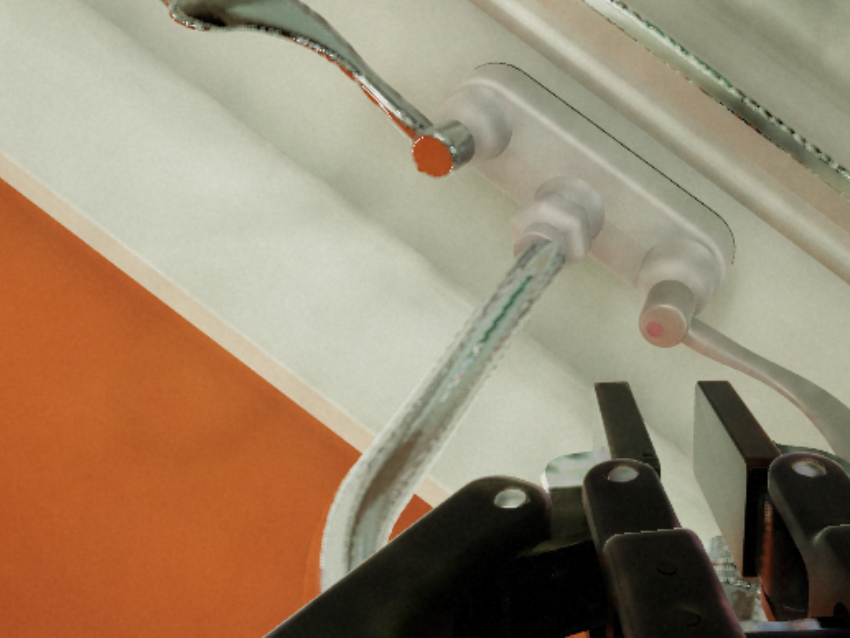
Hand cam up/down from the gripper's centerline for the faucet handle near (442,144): up
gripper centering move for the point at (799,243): 8.6 centimeters to the right, 0.5 centimeters up
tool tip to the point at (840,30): 28.0 centimeters
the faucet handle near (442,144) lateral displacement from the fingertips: 5.5 centimeters to the left
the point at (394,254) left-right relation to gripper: left
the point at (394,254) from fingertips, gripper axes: 8.7 centimeters to the left, 1.4 centimeters down, 22.3 centimeters forward
